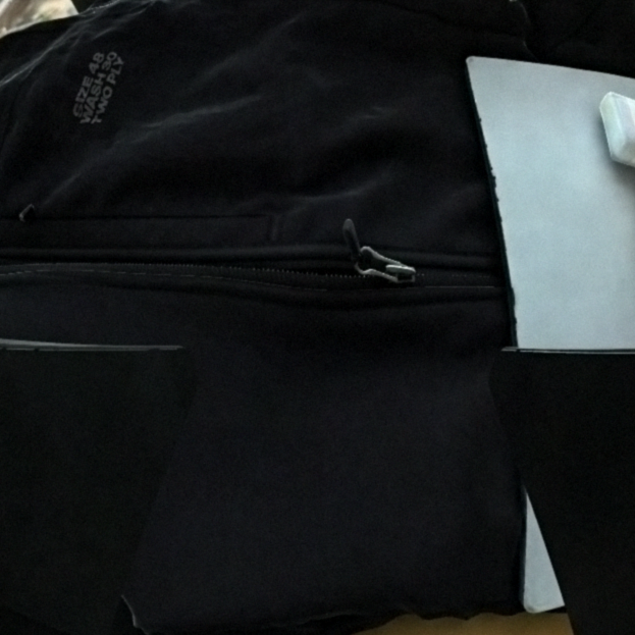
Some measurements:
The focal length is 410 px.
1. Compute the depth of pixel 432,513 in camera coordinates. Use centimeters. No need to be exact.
15cm
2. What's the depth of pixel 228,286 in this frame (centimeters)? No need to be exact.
17cm
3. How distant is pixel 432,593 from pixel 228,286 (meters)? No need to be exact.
0.15m
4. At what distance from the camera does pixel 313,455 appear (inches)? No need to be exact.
6in
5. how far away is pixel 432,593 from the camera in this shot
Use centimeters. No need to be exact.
14cm
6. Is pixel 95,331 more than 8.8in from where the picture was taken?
no
